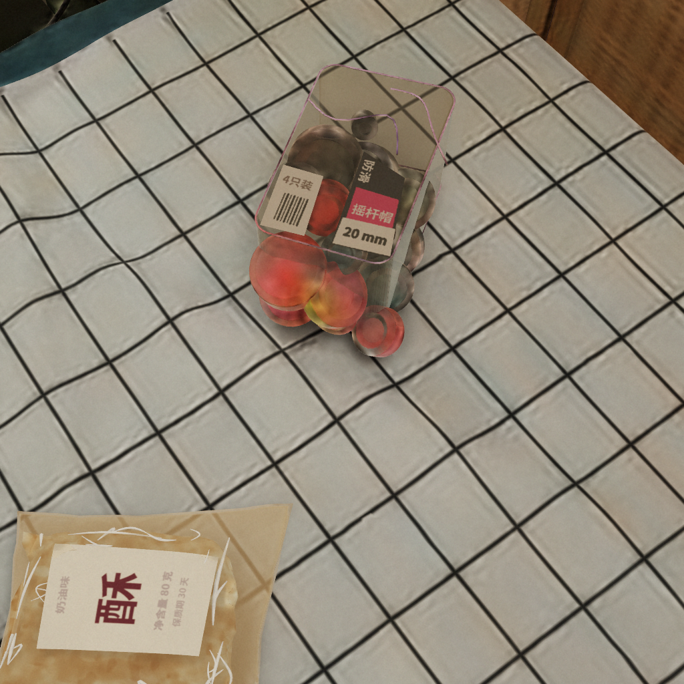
Of the two, pixel [69, 640] and pixel [681, 226], which is closest to the camera?
Options: pixel [69, 640] | pixel [681, 226]
pixel [69, 640]
Need depth of pixel [35, 439] from the camera.
Options: 103.8 cm | 26.8 cm | 204.2 cm | 52.7 cm
52.7 cm
Camera-to-pixel [583, 310] range?
Options: 57.2 cm | 92.5 cm | 241.8 cm | 149.6 cm
57.2 cm
Which one's further back, pixel [349, 590] or pixel [644, 252]?
Options: pixel [644, 252] | pixel [349, 590]
pixel [644, 252]
Estimate depth: pixel [45, 262].
Options: 56.6 cm | 107.7 cm
56.6 cm
